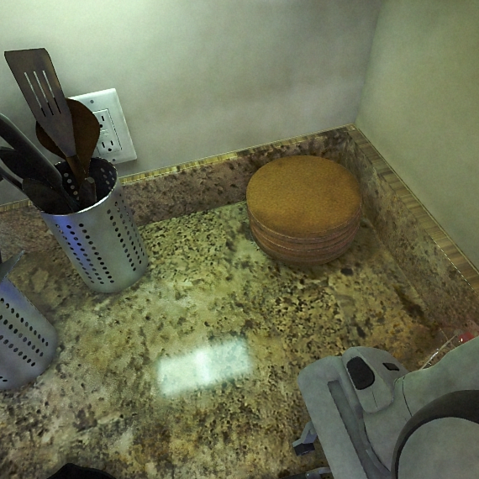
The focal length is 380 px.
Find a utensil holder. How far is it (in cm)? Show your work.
Location: (98, 216)
Edges: (64, 252), (130, 208)
Size in the image = √((130 − 64)² + (252 − 208)²) = 79 px
Actual size ≈ 11.3 cm
Depth = focal length × actual size ÷ size in the image = 380 × 11.3 ÷ 79 = 54.4 cm
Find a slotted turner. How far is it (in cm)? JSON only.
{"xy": [19, 60], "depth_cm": 41.9}
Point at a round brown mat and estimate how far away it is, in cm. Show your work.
Location: (326, 186)
Edges: (246, 196), (361, 196)
Size in the image = 361 − 246 = 115 px
Actual size ≈ 17.8 cm
Depth = focal length × actual size ÷ size in the image = 380 × 17.8 ÷ 115 = 58.8 cm
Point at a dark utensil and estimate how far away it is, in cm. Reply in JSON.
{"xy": [36, 159], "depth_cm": 45.5}
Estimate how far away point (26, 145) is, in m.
0.43
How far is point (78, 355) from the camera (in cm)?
55.9
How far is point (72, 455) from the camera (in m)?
0.48
